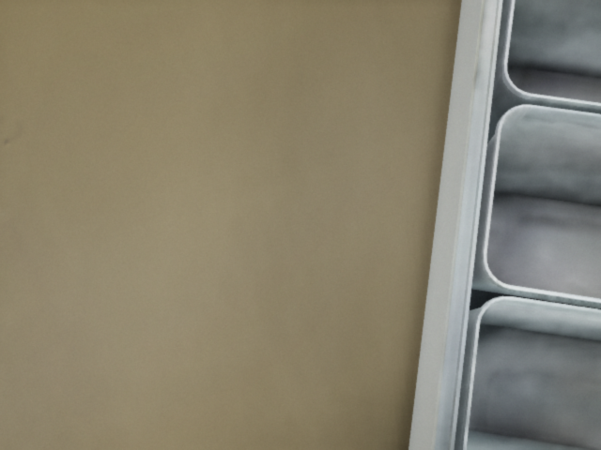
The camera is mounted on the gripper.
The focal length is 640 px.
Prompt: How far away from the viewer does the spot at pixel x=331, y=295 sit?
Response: about 28.3 centimetres

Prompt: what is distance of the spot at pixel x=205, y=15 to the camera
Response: about 30.6 centimetres

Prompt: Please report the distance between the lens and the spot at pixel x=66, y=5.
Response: about 31.0 centimetres

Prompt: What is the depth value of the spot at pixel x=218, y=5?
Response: about 30.7 centimetres

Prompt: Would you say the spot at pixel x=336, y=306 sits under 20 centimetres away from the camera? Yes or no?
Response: no

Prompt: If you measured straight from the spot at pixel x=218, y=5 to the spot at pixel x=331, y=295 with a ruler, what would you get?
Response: about 14.9 centimetres

